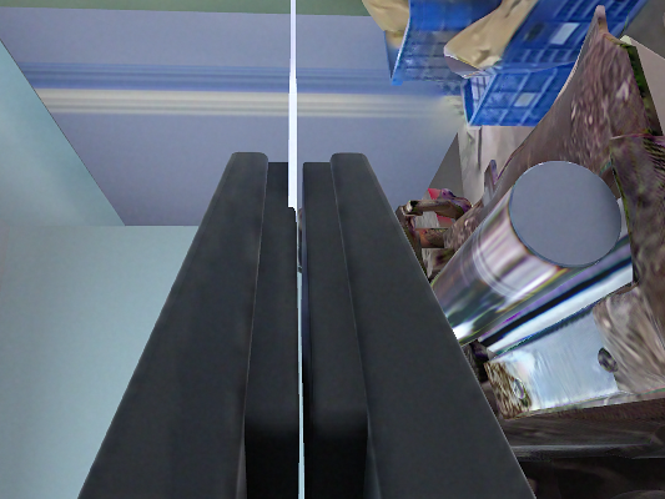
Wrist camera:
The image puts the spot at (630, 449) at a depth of 37.7 cm.
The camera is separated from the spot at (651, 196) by 19.0 cm.
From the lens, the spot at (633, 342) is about 20.5 cm away.
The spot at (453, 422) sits 3.3 cm from the camera.
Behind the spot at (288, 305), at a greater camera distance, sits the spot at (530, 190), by 15.8 cm.
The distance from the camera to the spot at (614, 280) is 22.5 cm.
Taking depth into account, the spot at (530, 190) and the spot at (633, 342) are 5.9 cm apart.
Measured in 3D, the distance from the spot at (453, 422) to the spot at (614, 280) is 21.3 cm.
